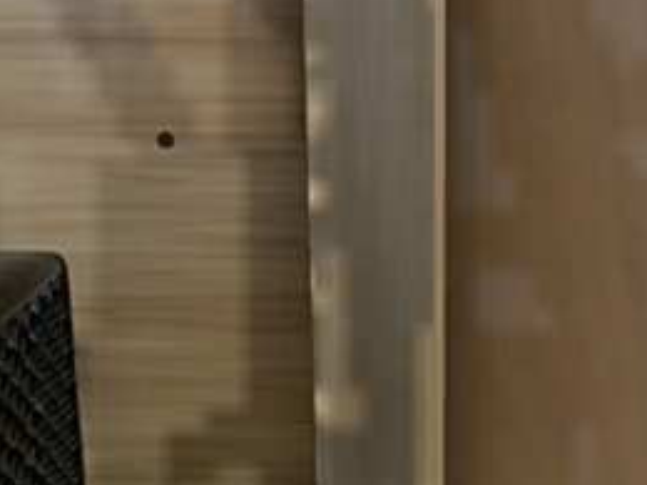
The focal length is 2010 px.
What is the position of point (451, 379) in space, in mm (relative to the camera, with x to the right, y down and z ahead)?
(11, 12, 172)

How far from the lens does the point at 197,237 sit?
0.16 meters

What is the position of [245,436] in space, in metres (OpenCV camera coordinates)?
(-0.006, 0.016, 0.166)

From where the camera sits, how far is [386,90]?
0.13 m

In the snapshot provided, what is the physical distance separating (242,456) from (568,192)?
0.03 m

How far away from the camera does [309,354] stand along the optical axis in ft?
0.53

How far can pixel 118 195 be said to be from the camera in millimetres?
157

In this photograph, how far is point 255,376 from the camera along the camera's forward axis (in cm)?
16.4

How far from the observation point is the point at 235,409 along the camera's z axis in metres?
0.17

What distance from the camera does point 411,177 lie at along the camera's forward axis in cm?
13.5

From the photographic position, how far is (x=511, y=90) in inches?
6.28

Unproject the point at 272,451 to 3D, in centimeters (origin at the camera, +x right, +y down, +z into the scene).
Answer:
(-0.4, 1.7, 16.7)

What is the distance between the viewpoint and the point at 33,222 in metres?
0.16
